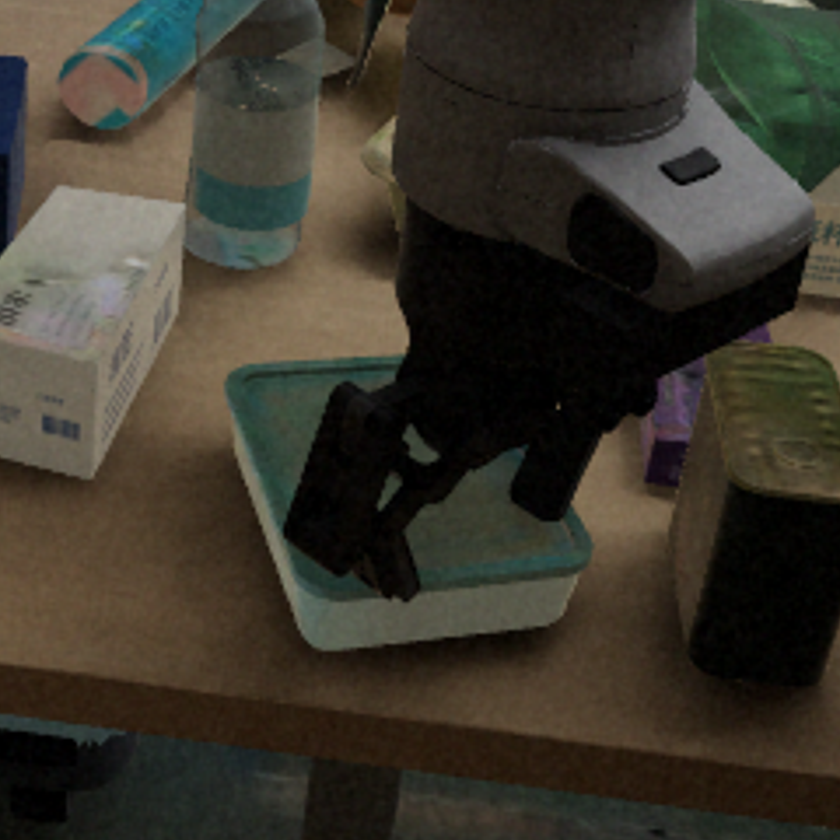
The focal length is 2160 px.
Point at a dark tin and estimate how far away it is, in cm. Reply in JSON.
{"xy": [789, 484], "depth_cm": 73.6}
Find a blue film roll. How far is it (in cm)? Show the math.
Pixel: (103, 85)
Endpoints: (128, 10), (181, 76)
Size in the image = √((181 - 128)² + (76 - 10)²) = 85 px
Physical size ≈ 4.4 cm
Depth = focal length × physical size / size in the image = 2160 × 4.4 / 85 = 111.8 cm
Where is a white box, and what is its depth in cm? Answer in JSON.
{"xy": [71, 348], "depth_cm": 82.6}
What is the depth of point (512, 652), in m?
0.782
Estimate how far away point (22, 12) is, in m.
1.211
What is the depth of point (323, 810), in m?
1.213
